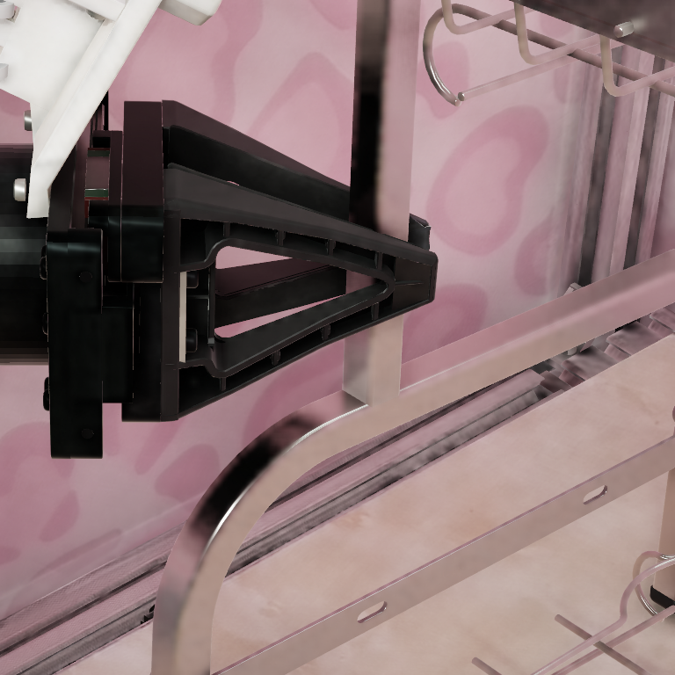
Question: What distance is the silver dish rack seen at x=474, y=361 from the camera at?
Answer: 557mm

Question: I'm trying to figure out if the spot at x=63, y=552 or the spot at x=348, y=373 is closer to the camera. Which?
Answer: the spot at x=348, y=373

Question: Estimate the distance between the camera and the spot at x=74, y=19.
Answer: 471mm

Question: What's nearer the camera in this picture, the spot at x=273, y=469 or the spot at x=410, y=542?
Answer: the spot at x=273, y=469

